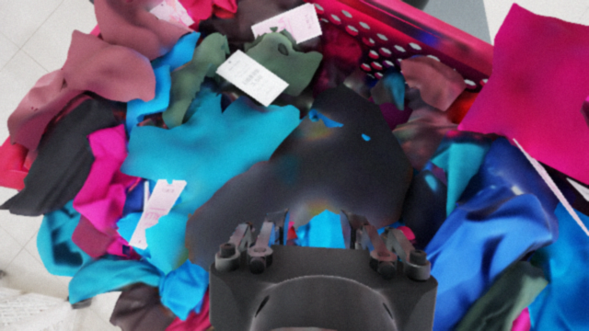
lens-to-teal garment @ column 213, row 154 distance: 0.336 meters
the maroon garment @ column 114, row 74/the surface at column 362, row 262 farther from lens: The maroon garment @ column 114, row 74
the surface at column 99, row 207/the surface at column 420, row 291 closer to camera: The surface at column 420, row 291
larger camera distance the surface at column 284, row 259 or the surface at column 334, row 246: The surface at column 334, row 246
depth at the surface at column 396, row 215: 0.312 meters
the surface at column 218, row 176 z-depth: 0.329 meters
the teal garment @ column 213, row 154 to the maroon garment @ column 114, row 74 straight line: 0.158 meters
